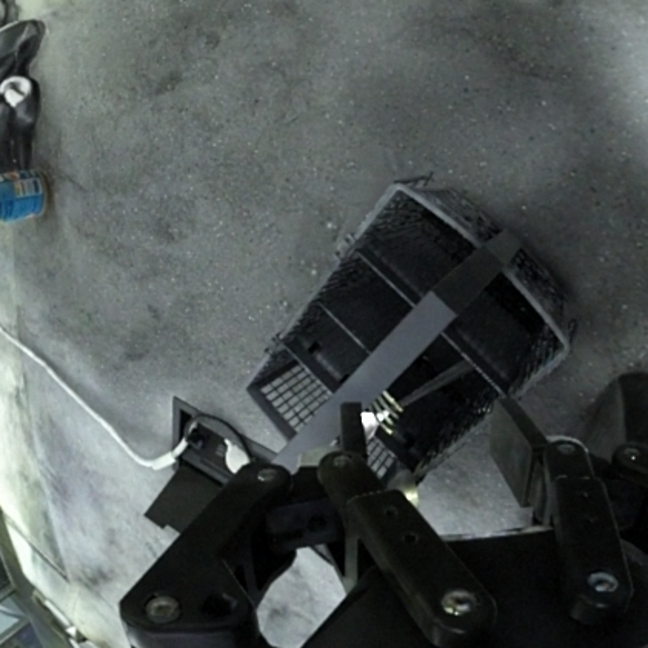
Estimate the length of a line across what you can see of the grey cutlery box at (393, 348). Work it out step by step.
Real size ≈ 15.2 cm
Opposite edges: (317, 282), (484, 427)
Apparent size = √((484 − 317)² + (427 − 282)²) = 221 px
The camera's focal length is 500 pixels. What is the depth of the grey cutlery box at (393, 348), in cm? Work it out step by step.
Depth = focal length × real size ÷ apparent size = 500 × 15.2 ÷ 221 = 34.4 cm
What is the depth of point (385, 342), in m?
0.23
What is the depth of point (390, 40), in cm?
38.4
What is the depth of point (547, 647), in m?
0.06
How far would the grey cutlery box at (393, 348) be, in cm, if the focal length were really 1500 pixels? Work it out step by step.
Depth = focal length × real size ÷ apparent size = 1500 × 15.2 ÷ 221 = 103.2 cm
